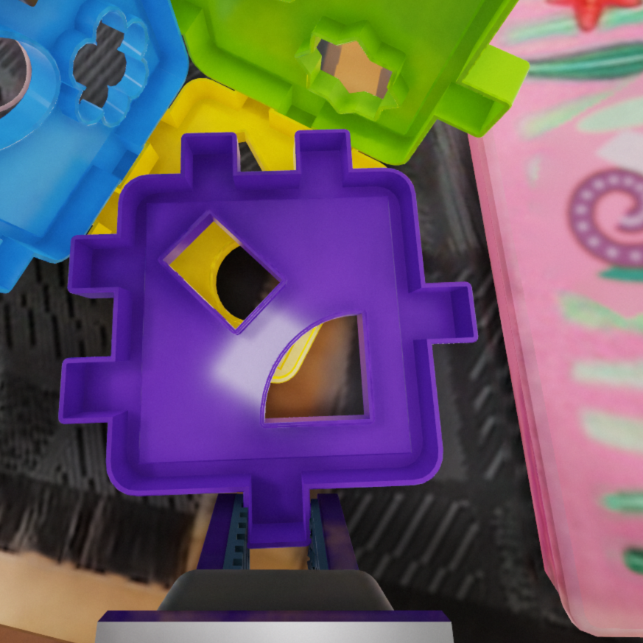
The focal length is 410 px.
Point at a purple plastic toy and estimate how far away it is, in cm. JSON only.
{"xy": [167, 416], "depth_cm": 12.7}
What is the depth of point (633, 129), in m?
0.146
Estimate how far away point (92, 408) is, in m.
0.129
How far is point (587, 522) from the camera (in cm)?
12.9
